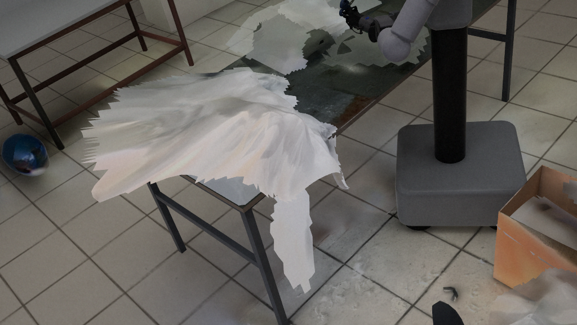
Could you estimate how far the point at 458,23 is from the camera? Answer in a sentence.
The camera is 1.87 meters from the point at 458,23.
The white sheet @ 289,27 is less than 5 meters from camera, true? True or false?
true
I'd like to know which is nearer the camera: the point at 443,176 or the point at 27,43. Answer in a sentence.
The point at 443,176 is closer.
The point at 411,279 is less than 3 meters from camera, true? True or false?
true
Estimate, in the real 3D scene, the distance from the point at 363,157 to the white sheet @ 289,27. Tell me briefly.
approx 0.85 meters
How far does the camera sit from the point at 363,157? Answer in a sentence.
It's roughly 2.83 meters from the lens.
